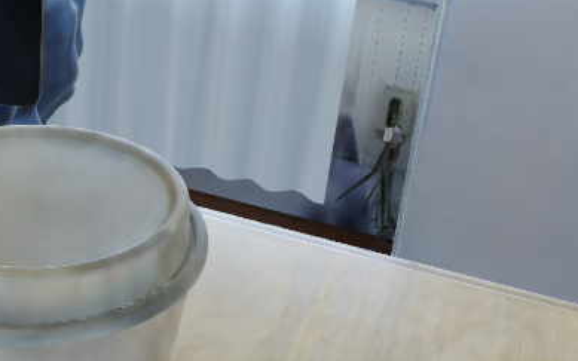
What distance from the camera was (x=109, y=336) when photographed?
0.231 meters

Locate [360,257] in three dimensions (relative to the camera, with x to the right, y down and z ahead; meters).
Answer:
(0.034, 0.037, 0.470)

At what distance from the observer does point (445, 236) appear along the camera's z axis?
1.391 meters

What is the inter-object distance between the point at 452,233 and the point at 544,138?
196 mm

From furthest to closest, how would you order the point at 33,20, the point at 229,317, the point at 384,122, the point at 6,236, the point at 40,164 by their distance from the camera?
the point at 384,122
the point at 229,317
the point at 40,164
the point at 6,236
the point at 33,20

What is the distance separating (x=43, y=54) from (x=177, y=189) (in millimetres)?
78

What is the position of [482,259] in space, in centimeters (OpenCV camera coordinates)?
(27.5, 11.2, 138.9)

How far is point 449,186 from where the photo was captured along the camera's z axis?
1356mm

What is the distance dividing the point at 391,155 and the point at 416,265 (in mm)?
1722

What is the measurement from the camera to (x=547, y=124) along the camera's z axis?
127.8 centimetres

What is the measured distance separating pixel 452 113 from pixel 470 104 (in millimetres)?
28

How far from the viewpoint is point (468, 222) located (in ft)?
4.495

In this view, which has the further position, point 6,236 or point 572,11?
point 572,11

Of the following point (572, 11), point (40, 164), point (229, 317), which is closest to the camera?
point (40, 164)

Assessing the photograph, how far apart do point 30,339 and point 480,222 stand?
1192mm

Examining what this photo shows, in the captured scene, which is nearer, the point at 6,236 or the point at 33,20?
the point at 33,20

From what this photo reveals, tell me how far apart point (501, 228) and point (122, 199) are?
1.158m

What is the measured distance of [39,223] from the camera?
0.787 ft

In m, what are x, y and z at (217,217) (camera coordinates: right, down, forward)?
(-0.035, 0.018, 0.490)

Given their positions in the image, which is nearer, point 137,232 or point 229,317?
point 137,232

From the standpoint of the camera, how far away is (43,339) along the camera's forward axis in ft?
0.720

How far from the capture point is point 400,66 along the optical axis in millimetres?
2092

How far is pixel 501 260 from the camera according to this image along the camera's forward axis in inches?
54.37
